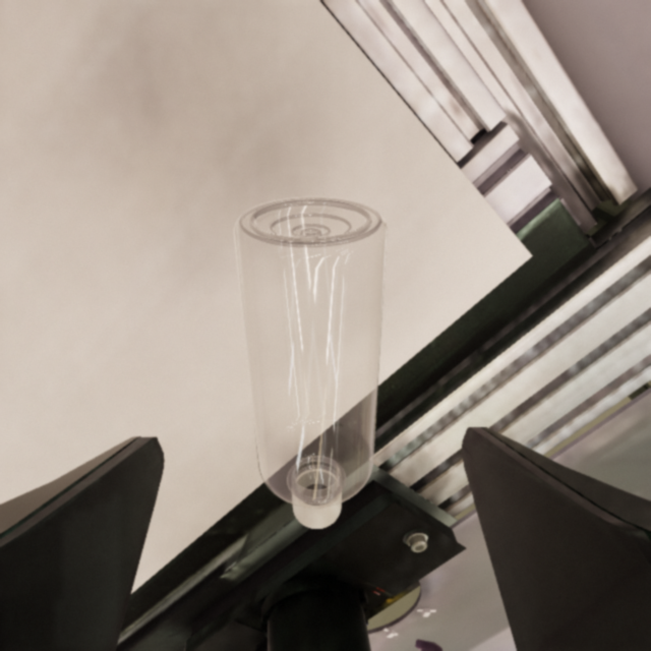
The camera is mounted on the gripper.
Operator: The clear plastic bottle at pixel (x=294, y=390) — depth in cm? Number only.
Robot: 19.2
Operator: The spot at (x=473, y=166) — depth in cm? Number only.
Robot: 23.1
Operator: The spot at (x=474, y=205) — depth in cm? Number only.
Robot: 22.2
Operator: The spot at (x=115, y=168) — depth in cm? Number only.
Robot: 19.5
